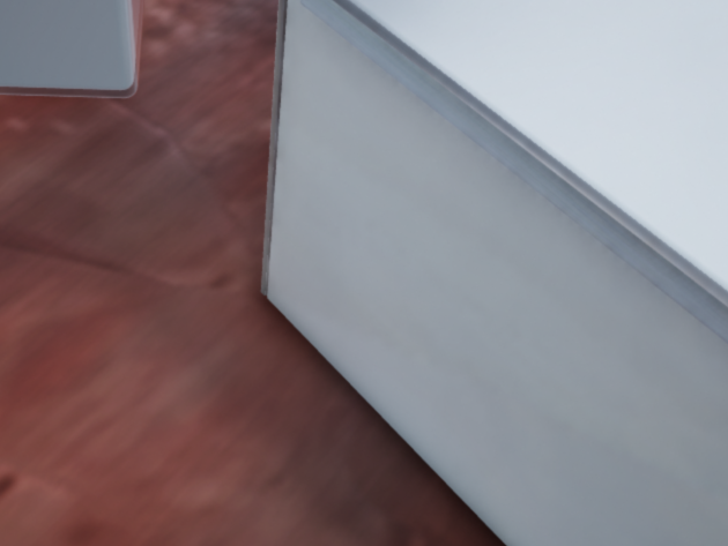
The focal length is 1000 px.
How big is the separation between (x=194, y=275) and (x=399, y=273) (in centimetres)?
9.5

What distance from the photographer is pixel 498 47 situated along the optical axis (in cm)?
19.7

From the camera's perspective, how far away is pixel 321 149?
0.250 m

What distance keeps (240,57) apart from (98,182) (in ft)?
0.279

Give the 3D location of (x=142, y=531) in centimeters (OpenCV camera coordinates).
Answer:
(-5.8, 6.8, 26.3)

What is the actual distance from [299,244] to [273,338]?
0.129 ft

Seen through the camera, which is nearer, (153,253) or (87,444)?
(87,444)

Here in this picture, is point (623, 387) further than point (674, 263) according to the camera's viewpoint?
Yes

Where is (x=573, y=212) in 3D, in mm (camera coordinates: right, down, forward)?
(40, -11, 189)

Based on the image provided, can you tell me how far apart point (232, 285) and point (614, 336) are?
15.2 cm

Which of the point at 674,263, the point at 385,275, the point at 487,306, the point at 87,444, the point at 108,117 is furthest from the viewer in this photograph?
the point at 108,117

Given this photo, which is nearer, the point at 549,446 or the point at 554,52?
the point at 554,52

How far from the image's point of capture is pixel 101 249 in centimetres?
32.2

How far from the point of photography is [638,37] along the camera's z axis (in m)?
0.205

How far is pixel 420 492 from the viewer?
0.280 m

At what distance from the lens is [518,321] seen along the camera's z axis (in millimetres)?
220

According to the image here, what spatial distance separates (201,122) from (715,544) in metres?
0.235

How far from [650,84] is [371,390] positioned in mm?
130

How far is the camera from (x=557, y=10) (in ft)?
0.681

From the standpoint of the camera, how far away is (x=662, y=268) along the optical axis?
0.179 meters

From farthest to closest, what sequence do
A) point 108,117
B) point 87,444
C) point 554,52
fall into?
point 108,117, point 87,444, point 554,52

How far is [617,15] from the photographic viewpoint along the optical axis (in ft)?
0.686

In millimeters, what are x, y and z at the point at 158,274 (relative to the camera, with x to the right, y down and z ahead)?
(-65, 0, 319)
